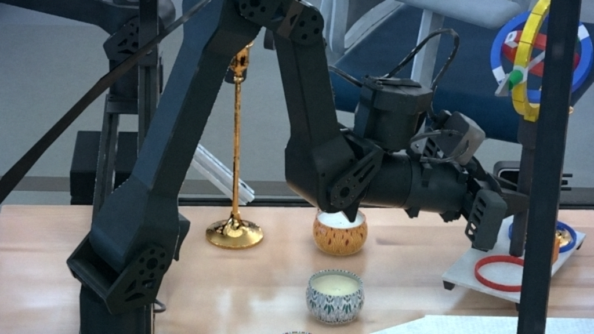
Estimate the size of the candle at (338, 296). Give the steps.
Actual size ≈ 6.2 cm
Endpoints: (305, 296), (364, 296)
Apparent size = 364 - 305 = 59 px
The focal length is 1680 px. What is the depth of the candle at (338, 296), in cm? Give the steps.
Depth = focal length · actual size / apparent size = 1680 · 6.2 / 59 = 176.5 cm
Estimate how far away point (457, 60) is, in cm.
327.0
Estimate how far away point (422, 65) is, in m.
3.03
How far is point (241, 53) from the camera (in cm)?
180.4
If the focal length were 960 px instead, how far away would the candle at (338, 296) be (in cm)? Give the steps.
Depth = focal length · actual size / apparent size = 960 · 6.2 / 59 = 100.9 cm
